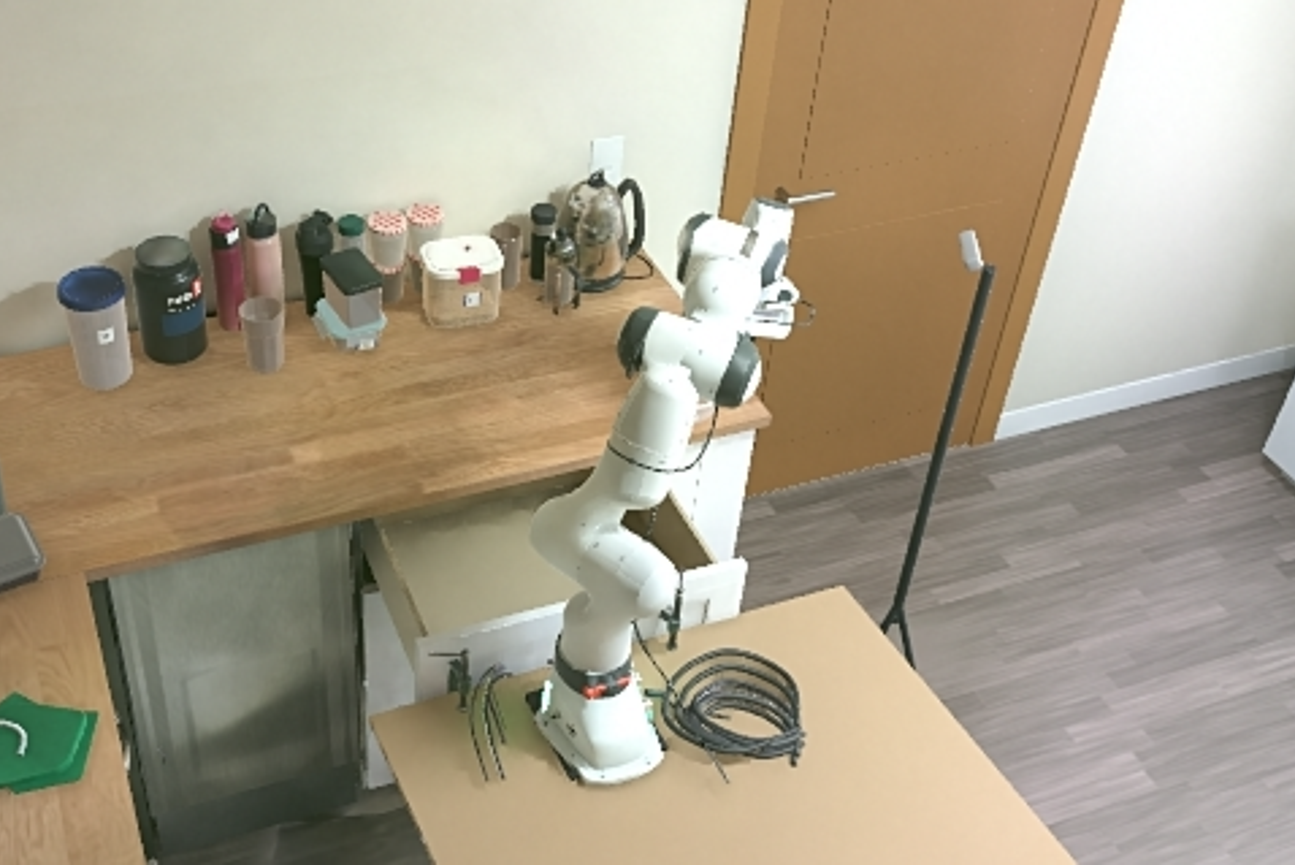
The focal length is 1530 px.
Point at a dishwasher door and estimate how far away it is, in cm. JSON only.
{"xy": [253, 668], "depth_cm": 284.4}
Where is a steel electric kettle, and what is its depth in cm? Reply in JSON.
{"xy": [600, 269], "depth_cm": 315.9}
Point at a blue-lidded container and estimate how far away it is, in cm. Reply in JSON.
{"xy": [101, 359], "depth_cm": 286.6}
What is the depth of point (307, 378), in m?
2.959
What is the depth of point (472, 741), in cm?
246.9
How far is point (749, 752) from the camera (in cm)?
242.9
